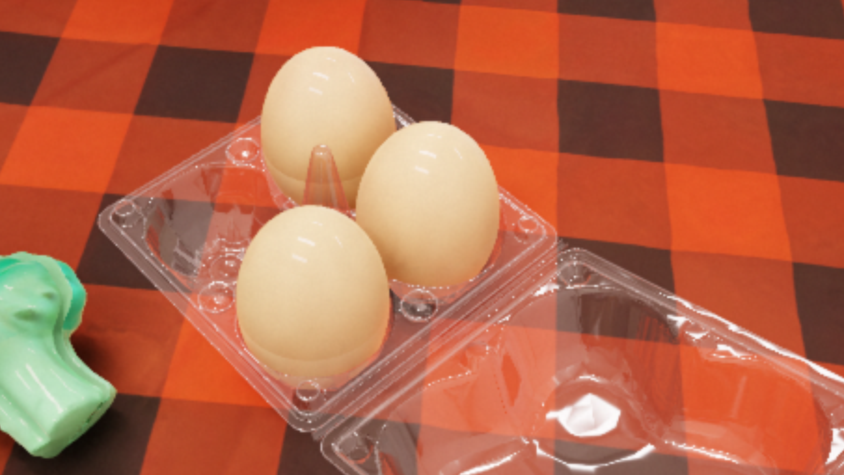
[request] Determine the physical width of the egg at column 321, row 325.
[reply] I'd estimate 4.3cm.
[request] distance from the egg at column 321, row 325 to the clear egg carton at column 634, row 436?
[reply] 10.0cm or so.
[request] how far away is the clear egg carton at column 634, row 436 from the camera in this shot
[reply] I'd say 30.3cm.
